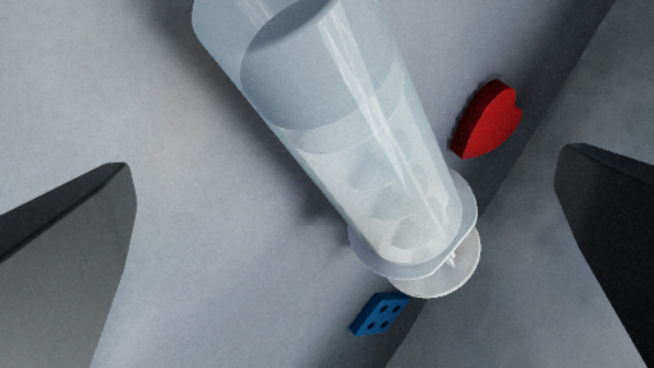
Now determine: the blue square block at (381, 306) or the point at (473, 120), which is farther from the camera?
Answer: blue square block at (381, 306)
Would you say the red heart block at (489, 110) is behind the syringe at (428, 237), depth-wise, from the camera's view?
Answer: yes
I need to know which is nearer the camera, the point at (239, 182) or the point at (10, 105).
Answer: point at (10, 105)
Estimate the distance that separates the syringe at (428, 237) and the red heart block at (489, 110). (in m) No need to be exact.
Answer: 0.12
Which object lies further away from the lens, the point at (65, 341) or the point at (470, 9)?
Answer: point at (470, 9)
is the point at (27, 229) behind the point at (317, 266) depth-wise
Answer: no
